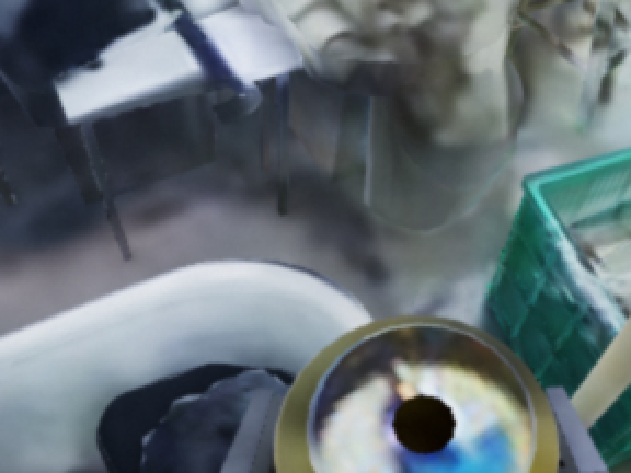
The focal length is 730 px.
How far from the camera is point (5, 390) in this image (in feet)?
2.49

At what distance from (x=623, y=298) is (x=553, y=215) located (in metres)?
0.25

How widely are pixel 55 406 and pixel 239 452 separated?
30.57 inches

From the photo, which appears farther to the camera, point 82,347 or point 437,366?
point 82,347

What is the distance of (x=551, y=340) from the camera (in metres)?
1.40

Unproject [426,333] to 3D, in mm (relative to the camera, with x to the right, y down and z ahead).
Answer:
(16, 15, 108)

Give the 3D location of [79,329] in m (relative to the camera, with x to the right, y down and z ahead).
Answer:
(-0.259, 0.105, 0.771)

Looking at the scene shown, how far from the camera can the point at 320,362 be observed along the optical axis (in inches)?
4.53

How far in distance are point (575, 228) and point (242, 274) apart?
84.4 centimetres

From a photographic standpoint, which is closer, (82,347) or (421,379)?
(421,379)

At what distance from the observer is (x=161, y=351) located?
844mm

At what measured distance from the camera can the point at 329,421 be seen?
102 mm

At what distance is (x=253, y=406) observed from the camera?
0.13 meters

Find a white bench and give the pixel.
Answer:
(128, 79)

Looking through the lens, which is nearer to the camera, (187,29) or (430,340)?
(430,340)

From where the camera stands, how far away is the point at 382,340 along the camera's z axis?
4.26 inches

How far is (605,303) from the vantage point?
116.3 centimetres

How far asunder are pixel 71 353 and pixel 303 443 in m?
0.72
